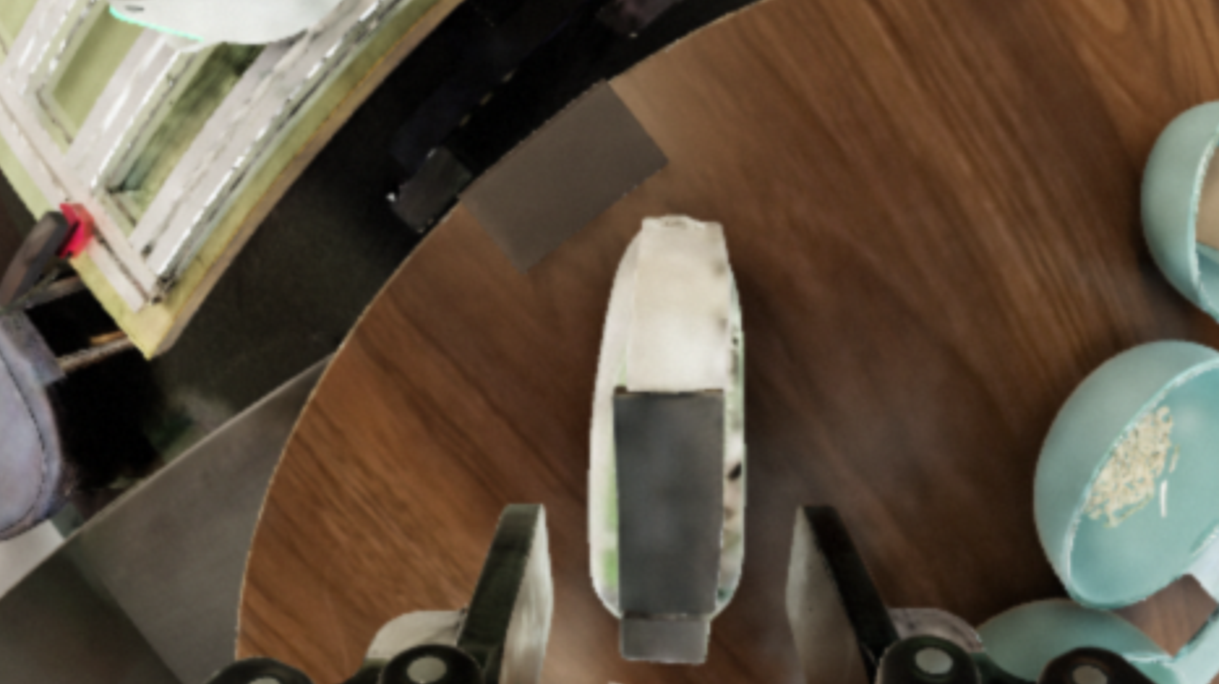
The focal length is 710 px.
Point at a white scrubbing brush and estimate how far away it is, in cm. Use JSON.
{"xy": [690, 447], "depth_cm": 12.9}
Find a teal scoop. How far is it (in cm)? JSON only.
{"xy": [1139, 442], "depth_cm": 18.6}
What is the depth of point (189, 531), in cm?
101.4
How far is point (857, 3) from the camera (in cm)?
15.3
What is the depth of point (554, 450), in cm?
19.8
